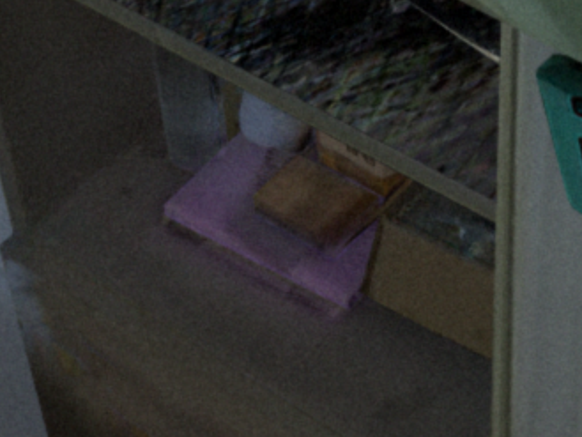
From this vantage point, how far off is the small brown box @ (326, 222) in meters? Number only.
1.48
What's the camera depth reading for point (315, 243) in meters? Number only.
1.49
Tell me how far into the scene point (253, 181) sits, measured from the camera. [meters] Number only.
1.54
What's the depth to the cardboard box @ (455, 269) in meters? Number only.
1.39
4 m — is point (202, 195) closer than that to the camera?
Yes.
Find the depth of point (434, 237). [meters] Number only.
1.41
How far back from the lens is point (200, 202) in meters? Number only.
1.53
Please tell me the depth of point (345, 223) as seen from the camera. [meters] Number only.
1.48
